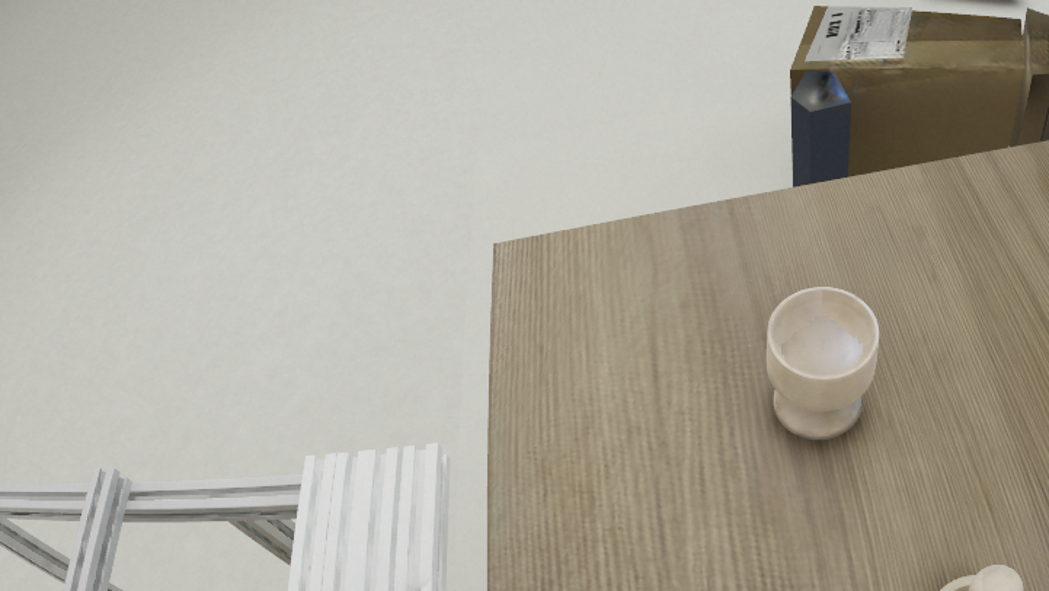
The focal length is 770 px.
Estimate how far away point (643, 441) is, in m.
0.352
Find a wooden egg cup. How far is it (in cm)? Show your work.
Location: (830, 386)
Edges: (767, 363), (875, 363)
Apparent span = 875 − 767 = 108 px
Actual span ≈ 4.5 cm
Distance = focal length × actual span / apparent span = 770 × 4.5 / 108 = 32.1 cm
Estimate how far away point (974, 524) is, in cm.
29.1
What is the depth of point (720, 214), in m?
0.442
